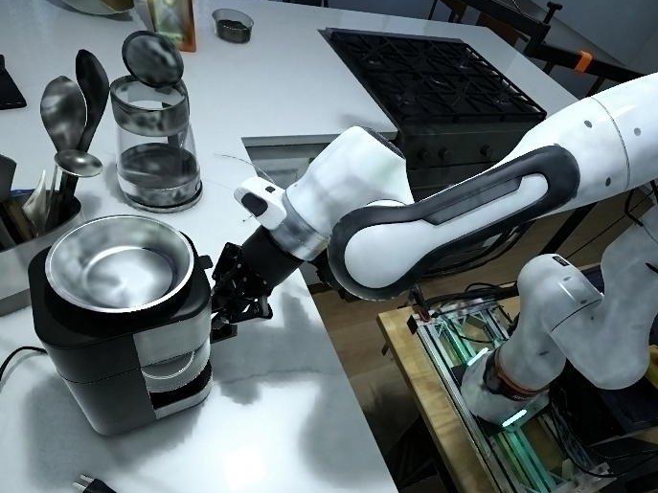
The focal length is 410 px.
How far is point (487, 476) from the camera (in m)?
0.88
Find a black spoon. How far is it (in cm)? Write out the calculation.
Pixel: (87, 70)
Opposite edges: (92, 53), (93, 136)
Apparent span = √((93 − 92)² + (136 − 53)²) = 83 px
Physical span ≈ 11.8 cm
Distance = focal length × physical span ÷ apparent span = 410 × 11.8 ÷ 83 = 58.3 cm
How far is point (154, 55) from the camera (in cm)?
70.9
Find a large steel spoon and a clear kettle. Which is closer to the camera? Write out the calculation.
Large steel spoon: at (59, 109), depth ≈ 60.2 cm
Clear kettle: at (155, 112), depth ≈ 70.3 cm
Comparison: 60.2 < 70.3
Answer: large steel spoon
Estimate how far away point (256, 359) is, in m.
0.71
